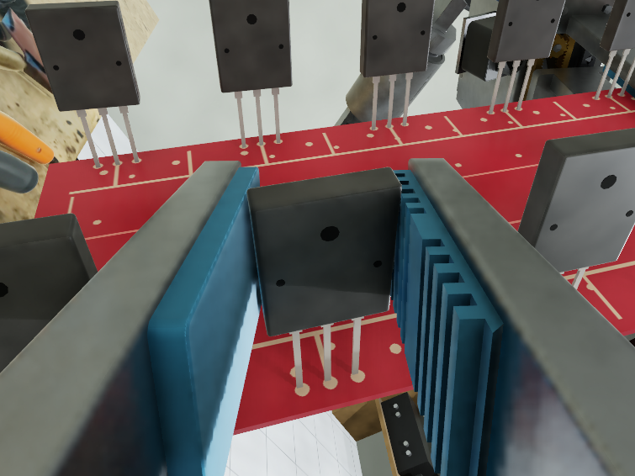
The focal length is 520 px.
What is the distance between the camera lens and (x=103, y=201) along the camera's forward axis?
144 mm

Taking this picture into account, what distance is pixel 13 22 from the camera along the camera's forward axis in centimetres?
54.8

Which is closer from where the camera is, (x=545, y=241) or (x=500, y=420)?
(x=500, y=420)

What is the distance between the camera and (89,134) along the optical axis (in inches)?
5.86

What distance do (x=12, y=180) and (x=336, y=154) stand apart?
1.333 ft

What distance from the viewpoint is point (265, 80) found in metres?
0.15

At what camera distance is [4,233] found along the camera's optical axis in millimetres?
64

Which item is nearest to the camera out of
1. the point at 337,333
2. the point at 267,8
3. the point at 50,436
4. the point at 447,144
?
the point at 50,436

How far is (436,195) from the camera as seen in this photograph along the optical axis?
6.4 cm

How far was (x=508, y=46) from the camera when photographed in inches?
6.21

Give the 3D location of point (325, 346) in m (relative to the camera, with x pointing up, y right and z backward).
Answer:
(-0.019, 0.002, -0.094)

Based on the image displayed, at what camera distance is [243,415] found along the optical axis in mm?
97

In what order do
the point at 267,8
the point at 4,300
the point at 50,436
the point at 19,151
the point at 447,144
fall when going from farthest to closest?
the point at 19,151 → the point at 447,144 → the point at 267,8 → the point at 4,300 → the point at 50,436

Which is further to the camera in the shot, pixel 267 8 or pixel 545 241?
pixel 267 8

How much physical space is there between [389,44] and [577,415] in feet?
0.45

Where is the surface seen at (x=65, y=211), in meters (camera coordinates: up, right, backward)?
(0.007, -0.067, -0.141)

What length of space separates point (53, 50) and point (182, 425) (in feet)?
0.39

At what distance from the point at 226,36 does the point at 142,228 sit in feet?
0.32

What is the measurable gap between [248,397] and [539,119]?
13.6 centimetres

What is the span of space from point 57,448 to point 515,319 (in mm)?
30

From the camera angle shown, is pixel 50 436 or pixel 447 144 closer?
pixel 50 436

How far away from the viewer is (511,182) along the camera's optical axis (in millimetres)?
147

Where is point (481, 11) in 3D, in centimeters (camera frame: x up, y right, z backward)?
(13.3, 9.6, -29.0)
